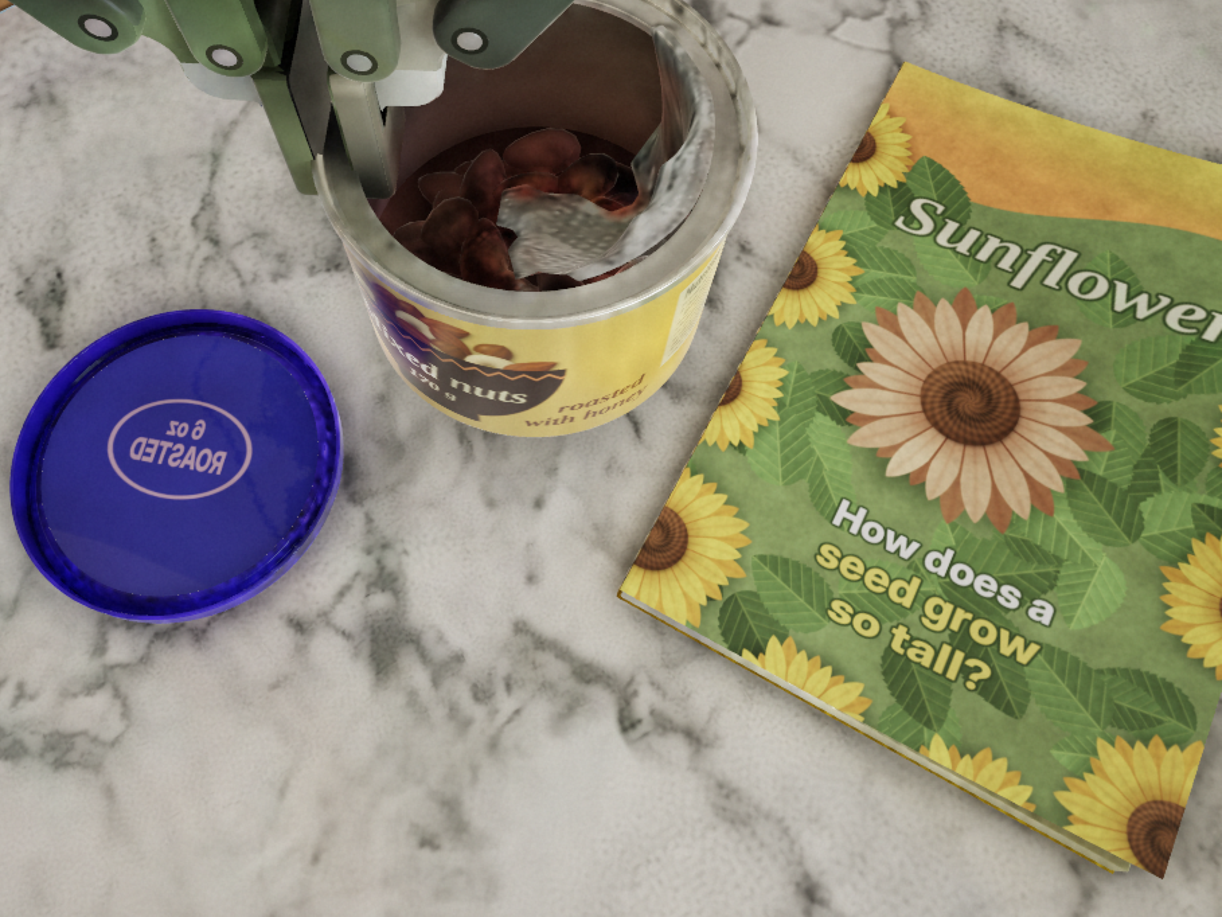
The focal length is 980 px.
- Quick check: the blue lid seen at x=149, y=469 wider than 7 centimeters? Return a boolean.
- True
- What depth would a depth sensor at the camera report for the green magazine?
- 24.7 centimeters.
